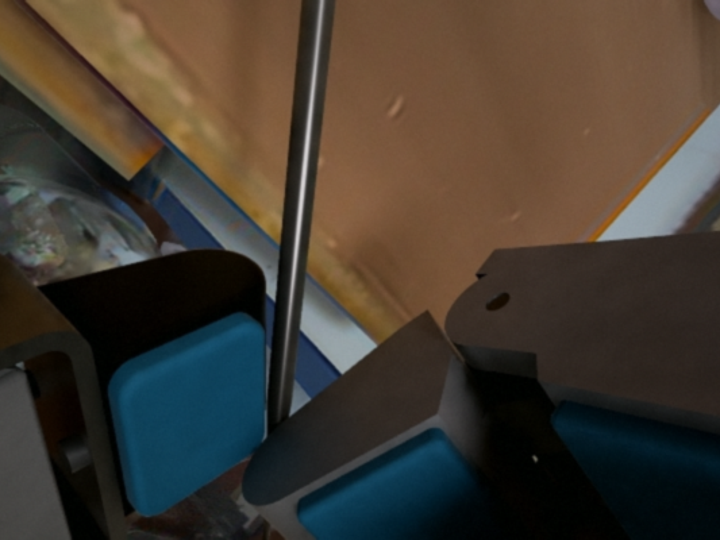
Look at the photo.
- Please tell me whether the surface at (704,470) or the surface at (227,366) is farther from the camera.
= surface at (227,366)
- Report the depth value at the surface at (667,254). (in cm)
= 5.4
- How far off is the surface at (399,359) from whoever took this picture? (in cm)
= 6.9
